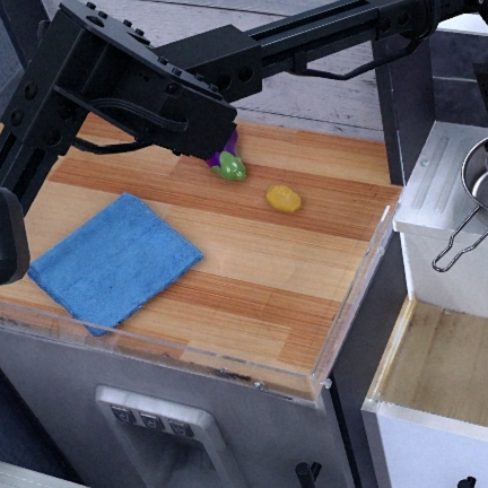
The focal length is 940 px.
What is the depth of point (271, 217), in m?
0.760
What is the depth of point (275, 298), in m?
0.703
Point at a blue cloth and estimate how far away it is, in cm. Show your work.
Pixel: (121, 251)
Endpoints: (61, 304), (165, 222)
Size in pixels = sqrt((165 - 61)^2 + (304 - 222)^2) = 132 px
Real size: about 10.4 cm
Distance = focal length * real size / size in pixels = 940 * 10.4 / 132 = 74.1 cm
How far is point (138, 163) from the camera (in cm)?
82.2
